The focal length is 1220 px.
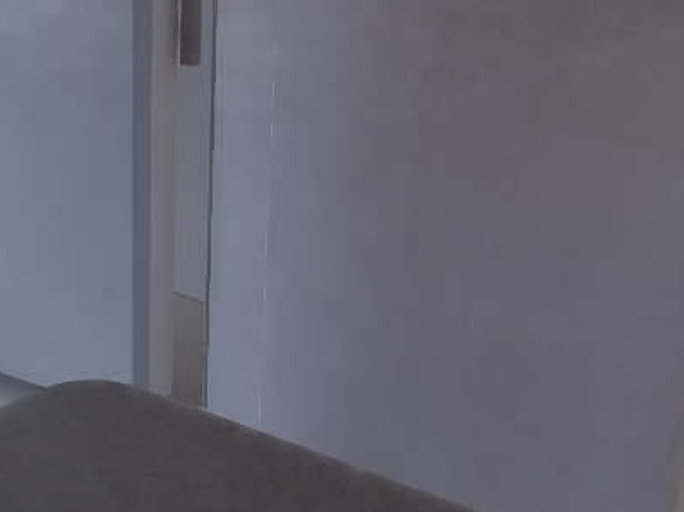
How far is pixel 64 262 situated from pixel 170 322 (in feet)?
0.243

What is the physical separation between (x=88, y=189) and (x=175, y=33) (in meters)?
0.102

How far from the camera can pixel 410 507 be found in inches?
11.90

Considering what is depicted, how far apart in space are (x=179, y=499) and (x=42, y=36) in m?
0.444

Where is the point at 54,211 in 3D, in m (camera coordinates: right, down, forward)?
(-0.169, -0.026, 0.717)

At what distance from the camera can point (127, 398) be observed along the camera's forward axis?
34.6cm

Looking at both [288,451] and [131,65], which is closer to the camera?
[288,451]

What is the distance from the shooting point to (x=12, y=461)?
0.309 m

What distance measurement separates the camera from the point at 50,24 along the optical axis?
677mm

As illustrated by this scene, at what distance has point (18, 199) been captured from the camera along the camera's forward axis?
2.385 ft

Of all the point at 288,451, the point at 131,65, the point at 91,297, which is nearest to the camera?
the point at 288,451

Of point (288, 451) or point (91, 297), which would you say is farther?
point (91, 297)

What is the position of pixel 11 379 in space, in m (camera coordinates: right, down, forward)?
(-0.214, 0.080, 0.794)

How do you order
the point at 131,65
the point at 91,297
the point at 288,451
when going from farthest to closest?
the point at 91,297, the point at 131,65, the point at 288,451

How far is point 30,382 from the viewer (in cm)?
76.8

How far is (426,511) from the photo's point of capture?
30.2 centimetres

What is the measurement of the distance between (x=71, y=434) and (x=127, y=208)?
377 mm

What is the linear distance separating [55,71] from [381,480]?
436 mm

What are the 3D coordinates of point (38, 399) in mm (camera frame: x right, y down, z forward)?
(-85, 40, 344)

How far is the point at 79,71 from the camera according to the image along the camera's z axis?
0.677 m

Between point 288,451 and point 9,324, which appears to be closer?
point 288,451

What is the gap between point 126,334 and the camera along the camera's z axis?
0.718 m

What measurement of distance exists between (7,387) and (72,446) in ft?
1.602
